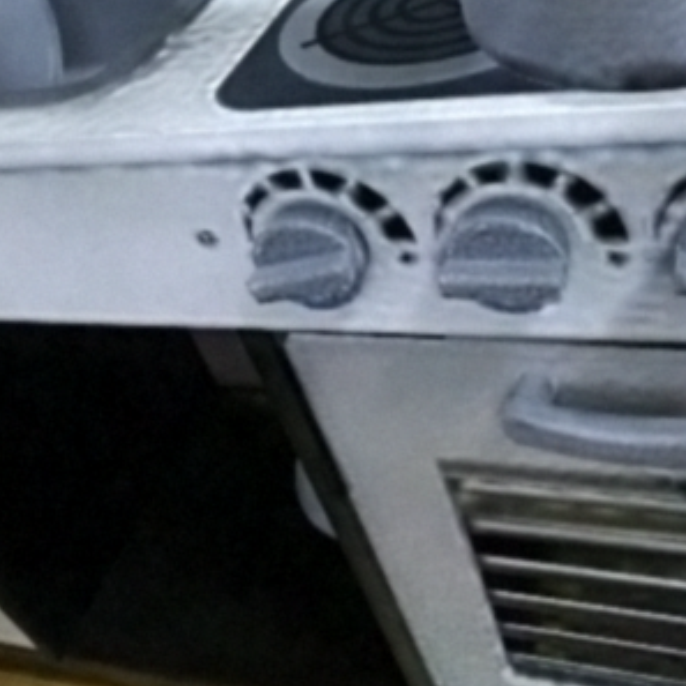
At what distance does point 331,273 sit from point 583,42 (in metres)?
0.11

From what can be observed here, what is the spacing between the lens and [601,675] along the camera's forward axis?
506mm

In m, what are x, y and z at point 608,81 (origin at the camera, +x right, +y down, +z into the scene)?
(0.068, -0.067, 0.222)

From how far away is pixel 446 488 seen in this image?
16.27 inches

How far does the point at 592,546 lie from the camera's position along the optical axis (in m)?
0.42

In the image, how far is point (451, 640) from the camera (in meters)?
0.52

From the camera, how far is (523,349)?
1.099 feet

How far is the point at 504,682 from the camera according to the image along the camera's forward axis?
53.2 centimetres

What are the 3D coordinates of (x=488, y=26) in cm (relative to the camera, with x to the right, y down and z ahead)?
(4.0, -8.7, 24.1)

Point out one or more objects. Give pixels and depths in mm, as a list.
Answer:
- oven door [684, 587]: 418 mm
- hob knob [488, 245]: 278 mm

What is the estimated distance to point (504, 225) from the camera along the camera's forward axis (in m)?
0.27

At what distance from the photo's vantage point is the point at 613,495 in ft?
1.27

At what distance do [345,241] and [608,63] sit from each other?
0.359 ft
